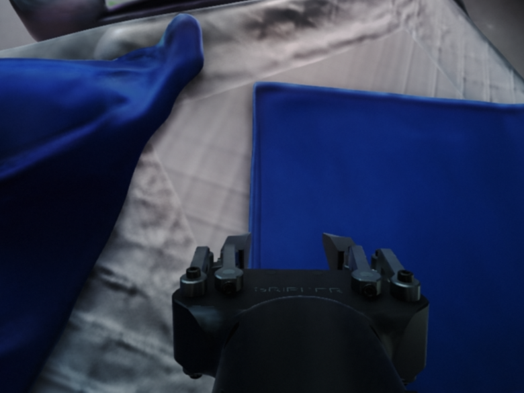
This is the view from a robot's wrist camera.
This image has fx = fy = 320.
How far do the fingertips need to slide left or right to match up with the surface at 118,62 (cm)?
16.5 cm left.
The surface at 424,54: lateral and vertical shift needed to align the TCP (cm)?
18.2 cm right, then 18.2 cm up.
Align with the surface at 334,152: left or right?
Right.
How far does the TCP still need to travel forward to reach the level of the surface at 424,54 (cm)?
20.2 cm.
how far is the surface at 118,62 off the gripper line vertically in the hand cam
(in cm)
14.9 cm up.
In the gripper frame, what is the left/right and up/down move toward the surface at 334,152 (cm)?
5.0 cm right, then 6.0 cm up.
